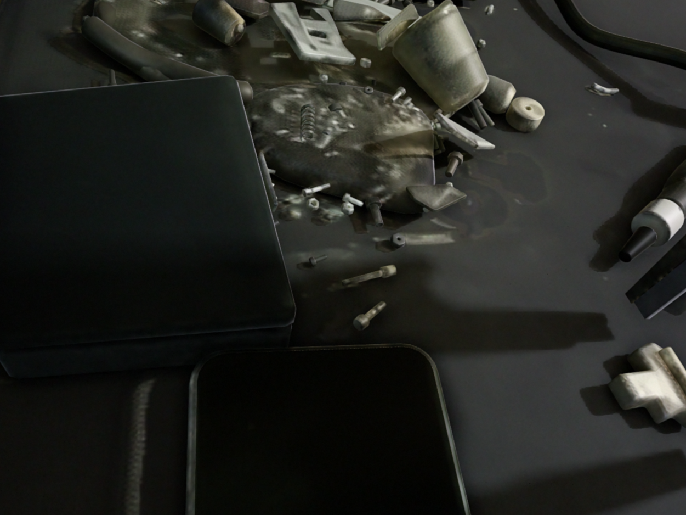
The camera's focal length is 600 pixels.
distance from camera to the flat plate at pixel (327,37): 273 millimetres
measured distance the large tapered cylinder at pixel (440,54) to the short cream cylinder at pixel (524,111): 58 millimetres
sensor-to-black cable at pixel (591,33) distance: 347 millimetres
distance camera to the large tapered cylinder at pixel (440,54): 268 millimetres
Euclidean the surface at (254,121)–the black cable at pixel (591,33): 214 millimetres
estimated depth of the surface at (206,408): 176 millimetres
